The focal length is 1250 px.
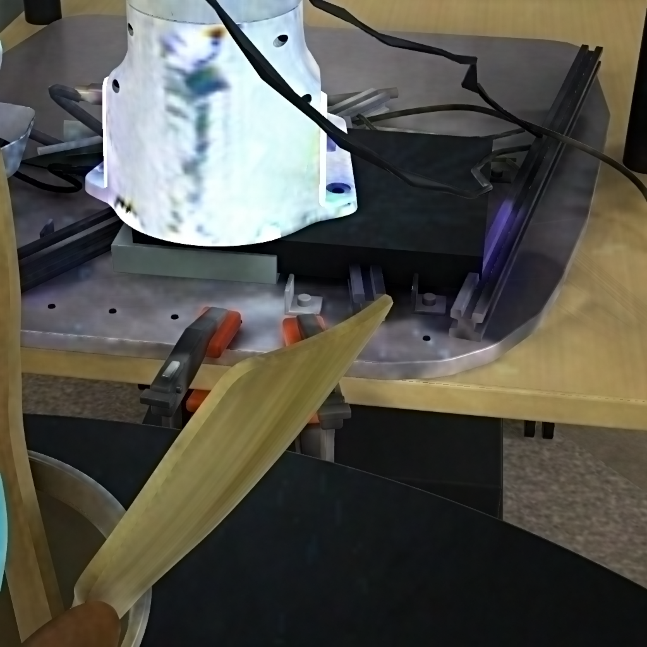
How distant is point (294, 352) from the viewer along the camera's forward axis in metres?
0.250

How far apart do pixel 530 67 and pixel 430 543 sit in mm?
691

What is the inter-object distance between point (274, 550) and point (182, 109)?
30.2 cm

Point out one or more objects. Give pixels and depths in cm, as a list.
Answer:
- wooden spatula (210,440): 25.3 cm

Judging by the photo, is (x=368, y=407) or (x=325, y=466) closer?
(x=325, y=466)

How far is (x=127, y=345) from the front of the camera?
75.9 cm

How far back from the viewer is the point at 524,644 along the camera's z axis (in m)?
0.535

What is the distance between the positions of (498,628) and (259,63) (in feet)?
1.046

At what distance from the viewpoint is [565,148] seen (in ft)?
3.316

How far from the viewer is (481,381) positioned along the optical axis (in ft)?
2.451

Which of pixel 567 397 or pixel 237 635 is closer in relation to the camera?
pixel 237 635

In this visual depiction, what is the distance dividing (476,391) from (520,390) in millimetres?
26

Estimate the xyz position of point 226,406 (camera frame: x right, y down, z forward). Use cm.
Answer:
(-1.9, 1.6, 24.5)

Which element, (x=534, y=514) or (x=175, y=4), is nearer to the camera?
(x=175, y=4)

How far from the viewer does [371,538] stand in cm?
59.1

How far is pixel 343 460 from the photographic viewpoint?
1579mm

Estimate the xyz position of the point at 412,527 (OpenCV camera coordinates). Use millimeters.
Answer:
(43, 98, 598)

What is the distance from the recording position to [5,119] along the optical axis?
3.047 feet
